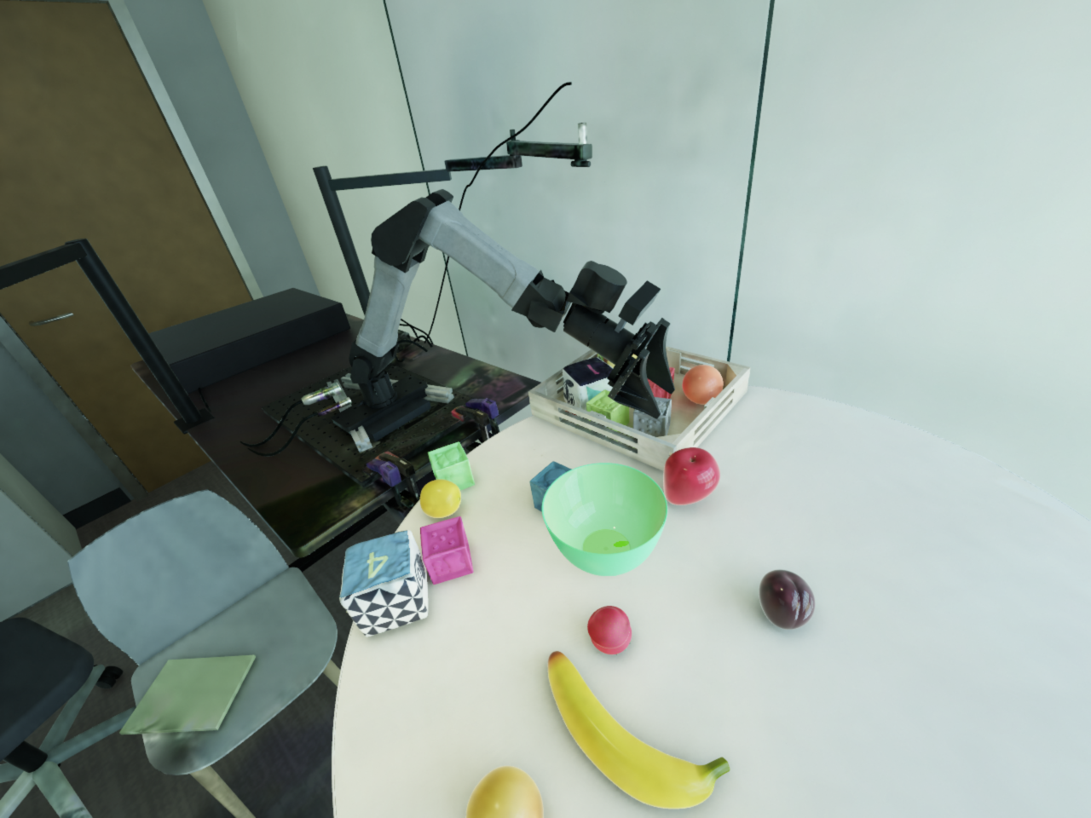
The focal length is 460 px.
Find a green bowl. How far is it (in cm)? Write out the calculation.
Pixel: (595, 518)
Edges: (548, 489), (657, 543)
Size in pixels = √((657 - 548)² + (543 - 489)²) = 122 px
True size ≈ 15.3 cm
Depth = focal length × true size / size in pixels = 460 × 15.3 / 122 = 57.7 cm
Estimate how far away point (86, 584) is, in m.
1.096
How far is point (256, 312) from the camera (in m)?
1.445
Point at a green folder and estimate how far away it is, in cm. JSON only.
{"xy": [182, 696], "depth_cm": 113.0}
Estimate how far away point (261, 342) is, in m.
1.299
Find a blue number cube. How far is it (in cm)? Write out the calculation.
Pixel: (392, 593)
Edges: (369, 540), (396, 627)
Size in pixels = √((396 - 369)² + (627 - 540)²) = 91 px
True size ≈ 10.7 cm
Depth = focal length × true size / size in pixels = 460 × 10.7 / 91 = 54.1 cm
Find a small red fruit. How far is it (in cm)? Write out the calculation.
Pixel: (604, 628)
Edges: (590, 637), (629, 624)
Size in pixels = √((629 - 590)² + (637 - 624)²) = 41 px
True size ≈ 4.3 cm
Depth = focal length × true size / size in pixels = 460 × 4.3 / 41 = 48.2 cm
